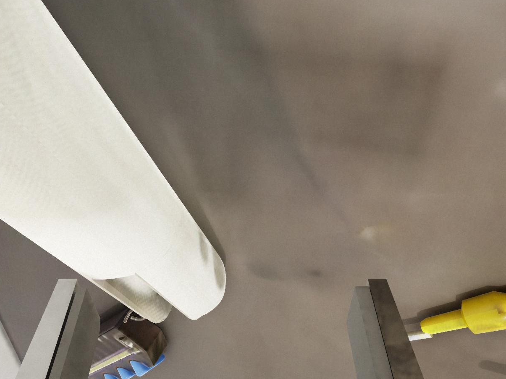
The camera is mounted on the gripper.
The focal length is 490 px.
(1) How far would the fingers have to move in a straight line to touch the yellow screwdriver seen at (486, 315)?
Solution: 15.0 cm
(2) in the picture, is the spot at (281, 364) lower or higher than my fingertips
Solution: lower
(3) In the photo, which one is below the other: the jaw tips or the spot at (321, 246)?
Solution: the jaw tips
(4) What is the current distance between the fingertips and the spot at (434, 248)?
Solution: 13.2 cm
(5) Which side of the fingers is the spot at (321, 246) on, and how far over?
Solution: right 4.2 cm
